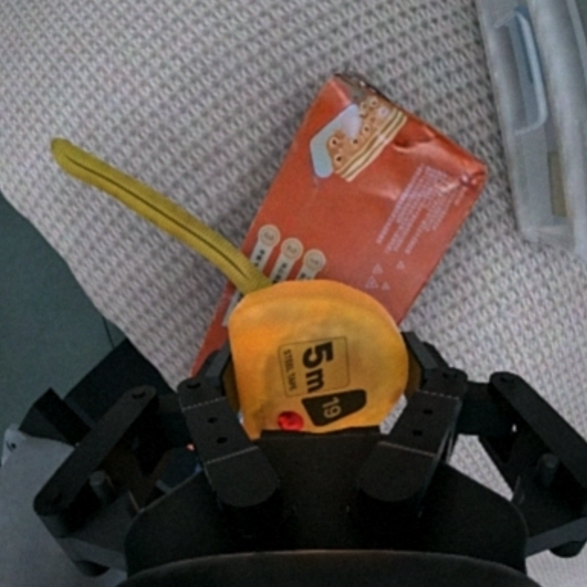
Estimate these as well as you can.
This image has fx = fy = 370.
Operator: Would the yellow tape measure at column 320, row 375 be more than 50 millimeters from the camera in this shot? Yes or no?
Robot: yes
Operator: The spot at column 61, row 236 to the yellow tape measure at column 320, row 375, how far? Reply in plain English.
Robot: 210 millimeters or so.
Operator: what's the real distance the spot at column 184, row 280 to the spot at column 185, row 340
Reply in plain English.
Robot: Close to 41 millimeters.
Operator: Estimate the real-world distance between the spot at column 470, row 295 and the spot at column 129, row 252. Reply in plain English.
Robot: They're about 222 millimeters apart.
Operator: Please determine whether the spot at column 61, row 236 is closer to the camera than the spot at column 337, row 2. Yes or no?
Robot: no
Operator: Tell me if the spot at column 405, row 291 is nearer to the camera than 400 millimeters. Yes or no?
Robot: yes
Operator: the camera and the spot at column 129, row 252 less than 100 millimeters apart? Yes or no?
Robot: no
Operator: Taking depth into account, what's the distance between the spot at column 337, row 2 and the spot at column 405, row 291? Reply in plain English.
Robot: Looks like 177 millimeters.
